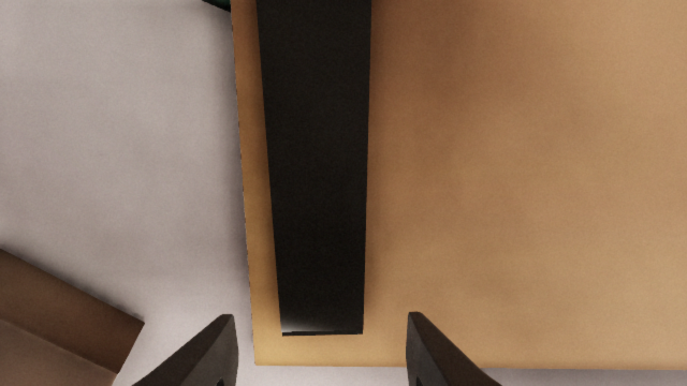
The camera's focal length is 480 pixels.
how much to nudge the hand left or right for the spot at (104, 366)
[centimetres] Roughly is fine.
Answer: 6 centimetres to the left, approximately.
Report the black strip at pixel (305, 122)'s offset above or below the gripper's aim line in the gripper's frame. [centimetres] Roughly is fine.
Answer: In the gripper's own frame, the vertical correction needed to align with the black strip at pixel (305, 122) is 5 centimetres up.
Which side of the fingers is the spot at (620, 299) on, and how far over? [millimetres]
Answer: 88 millimetres to the right to line up with the spot at (620, 299).
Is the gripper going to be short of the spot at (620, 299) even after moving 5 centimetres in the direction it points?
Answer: no
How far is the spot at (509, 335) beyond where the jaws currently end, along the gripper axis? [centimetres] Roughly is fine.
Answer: 2 centimetres forward.
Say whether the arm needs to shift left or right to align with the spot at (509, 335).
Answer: I'd say right.
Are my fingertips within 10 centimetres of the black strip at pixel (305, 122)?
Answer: yes
